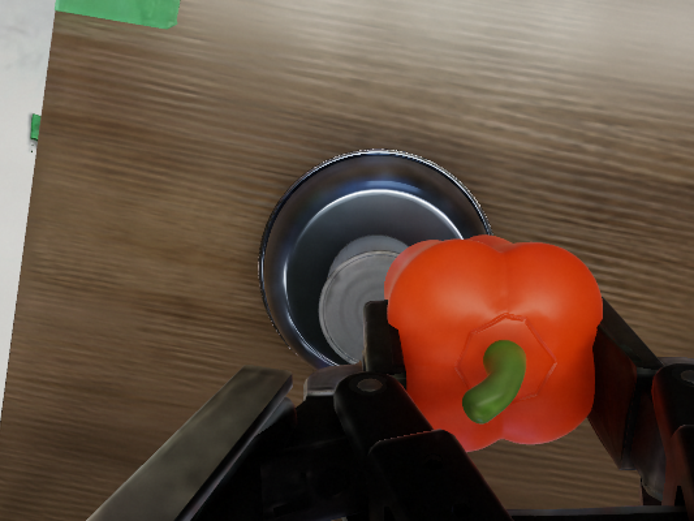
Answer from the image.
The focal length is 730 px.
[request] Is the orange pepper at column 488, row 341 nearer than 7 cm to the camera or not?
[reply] No.
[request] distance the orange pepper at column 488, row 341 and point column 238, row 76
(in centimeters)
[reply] 25 cm.
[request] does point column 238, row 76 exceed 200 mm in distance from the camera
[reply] Yes.
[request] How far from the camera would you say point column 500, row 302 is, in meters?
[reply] 0.14 m.
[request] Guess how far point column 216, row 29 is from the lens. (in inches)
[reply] 14 in.
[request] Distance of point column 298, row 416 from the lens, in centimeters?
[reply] 12 cm.
